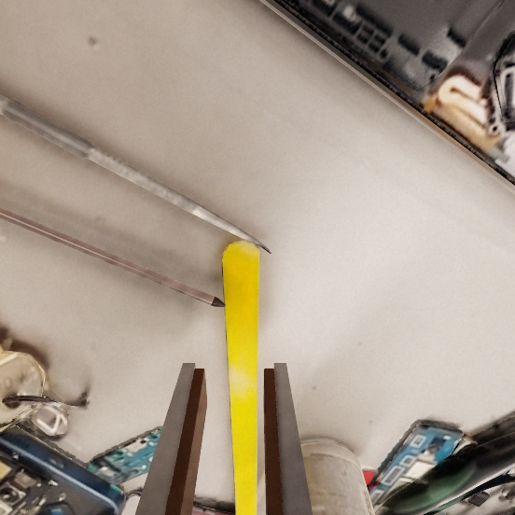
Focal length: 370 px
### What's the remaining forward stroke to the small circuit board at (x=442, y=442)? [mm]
About 19 mm along the axis.

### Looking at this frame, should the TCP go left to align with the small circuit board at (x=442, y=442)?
no

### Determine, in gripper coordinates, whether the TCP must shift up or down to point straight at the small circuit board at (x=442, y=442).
It's down in the gripper's frame.

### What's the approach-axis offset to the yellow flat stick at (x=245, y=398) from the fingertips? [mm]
18 mm in the pointing direction.

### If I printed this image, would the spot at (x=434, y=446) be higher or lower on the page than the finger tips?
The spot at (x=434, y=446) is lower in the image.

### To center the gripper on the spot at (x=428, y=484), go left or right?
That's right.

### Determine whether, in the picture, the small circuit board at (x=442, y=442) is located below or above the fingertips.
In the picture, the small circuit board at (x=442, y=442) is below the fingertips.

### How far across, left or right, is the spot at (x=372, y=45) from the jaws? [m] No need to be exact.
About 0.04 m to the right.

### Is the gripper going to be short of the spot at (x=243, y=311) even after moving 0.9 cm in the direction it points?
yes

